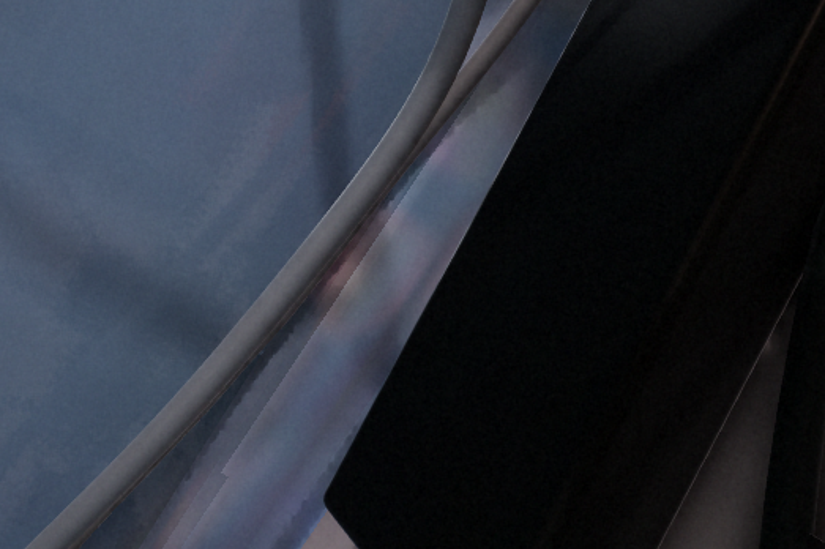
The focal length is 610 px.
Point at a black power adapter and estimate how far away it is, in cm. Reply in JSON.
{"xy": [570, 472], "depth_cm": 8.6}
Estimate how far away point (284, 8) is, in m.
0.14
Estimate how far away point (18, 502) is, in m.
0.17
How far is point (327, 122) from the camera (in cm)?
15.2
